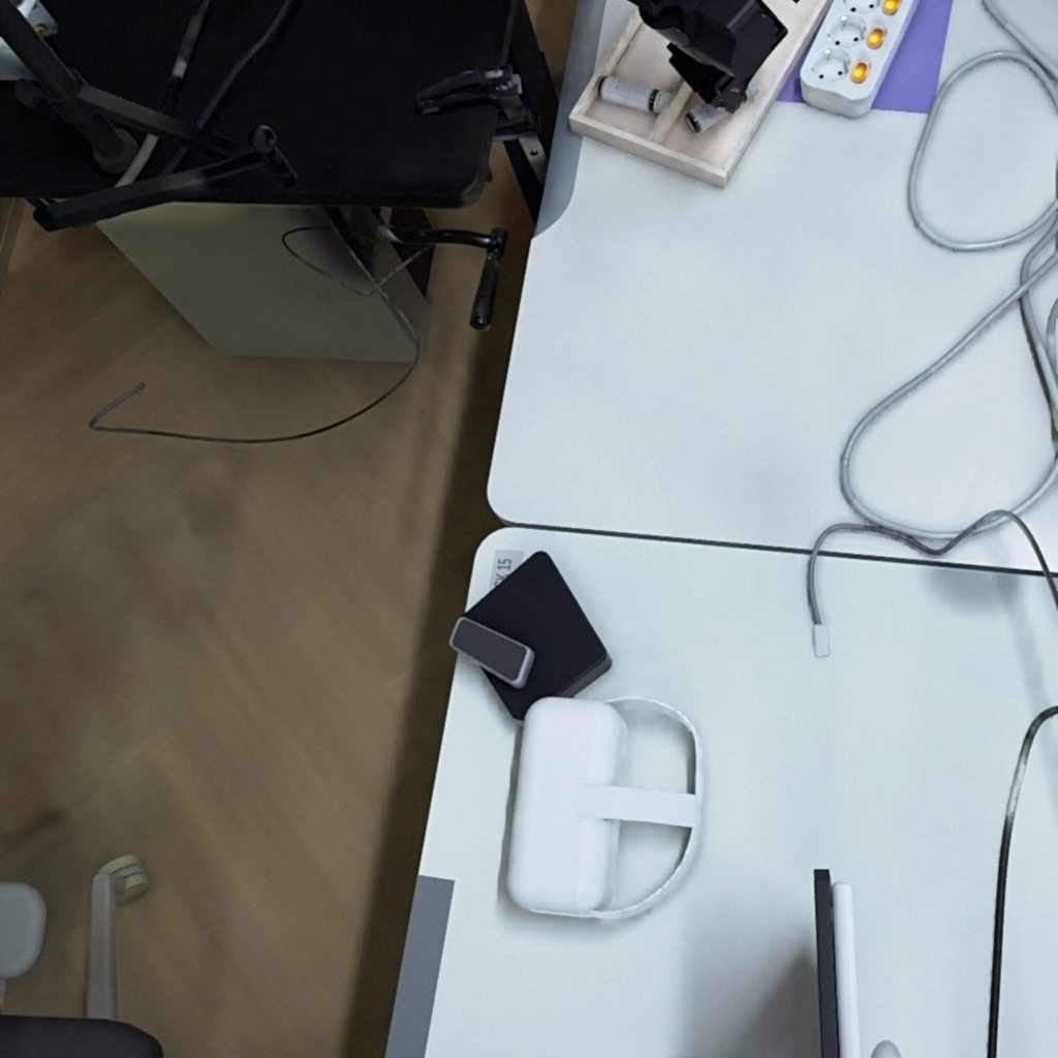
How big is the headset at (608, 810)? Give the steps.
True size ≈ 19.0 cm
Opposite edges: (596, 917), (621, 697)
Size in pixels = √((621 - 596)² + (917 - 697)²) = 221 px
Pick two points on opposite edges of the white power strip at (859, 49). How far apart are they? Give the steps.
True size ≈ 8.0 cm
Opposite edges: (818, 31), (890, 64)
Size in pixels = √((890 - 818)² + (64 - 31)²) = 79 px
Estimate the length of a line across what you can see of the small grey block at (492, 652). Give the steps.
True size ≈ 8.0 cm
Opposite edges: (452, 632), (528, 670)
Size in pixels = √((528 - 452)² + (670 - 632)²) = 85 px
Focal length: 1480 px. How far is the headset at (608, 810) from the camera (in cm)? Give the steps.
Depth = focal length · true size / size in pixels = 1480 · 19.0 / 221 = 127.2 cm
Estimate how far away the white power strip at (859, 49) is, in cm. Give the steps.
Depth = focal length · true size / size in pixels = 1480 · 8.0 / 79 = 149.9 cm
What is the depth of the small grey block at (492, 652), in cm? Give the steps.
Depth = focal length · true size / size in pixels = 1480 · 8.0 / 85 = 139.3 cm
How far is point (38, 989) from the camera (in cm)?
214.5
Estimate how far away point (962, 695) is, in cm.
130.7
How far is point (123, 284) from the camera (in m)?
2.508
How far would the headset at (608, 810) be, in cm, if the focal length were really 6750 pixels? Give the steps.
Depth = focal length · true size / size in pixels = 6750 · 19.0 / 221 = 580.3 cm
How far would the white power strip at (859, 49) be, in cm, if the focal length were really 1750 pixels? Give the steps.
Depth = focal length · true size / size in pixels = 1750 · 8.0 / 79 = 177.2 cm
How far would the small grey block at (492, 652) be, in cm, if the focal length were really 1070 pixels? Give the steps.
Depth = focal length · true size / size in pixels = 1070 · 8.0 / 85 = 100.7 cm
